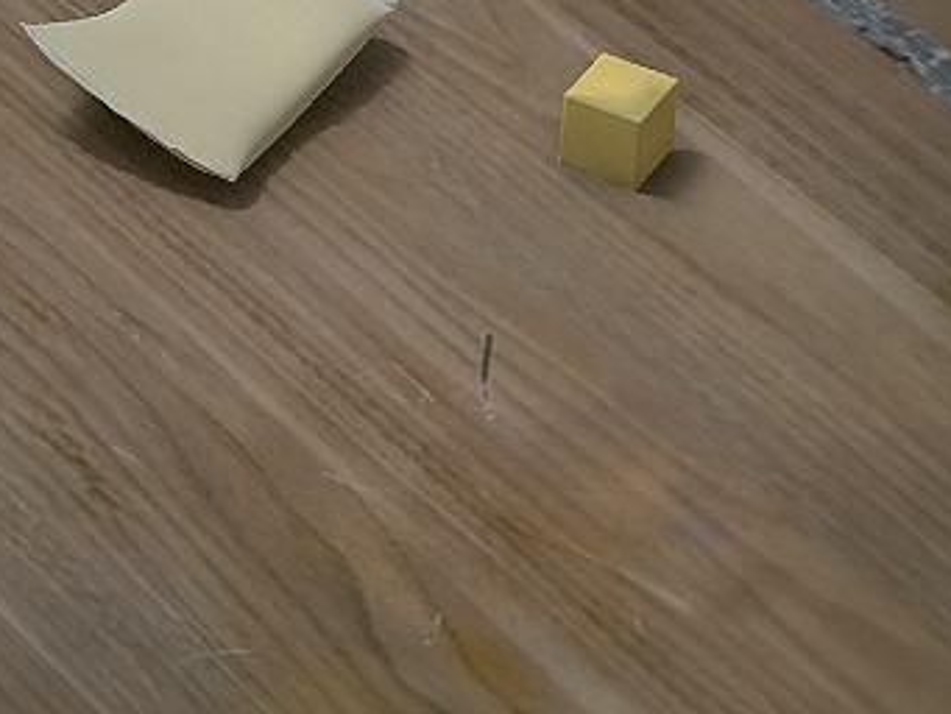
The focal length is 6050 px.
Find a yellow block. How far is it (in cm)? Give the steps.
Position in the image: (609, 104)
Edge pixels: (598, 178), (638, 64)
Span in pixels = √((638 − 598)² + (178 − 64)²) = 121 px
Actual span ≈ 3.5 cm
Distance = focal length × actual span / span in pixels = 6050 × 3.5 / 121 = 175.0 cm
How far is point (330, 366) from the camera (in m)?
1.66
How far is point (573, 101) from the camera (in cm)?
172.1
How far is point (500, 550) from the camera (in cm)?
159.9
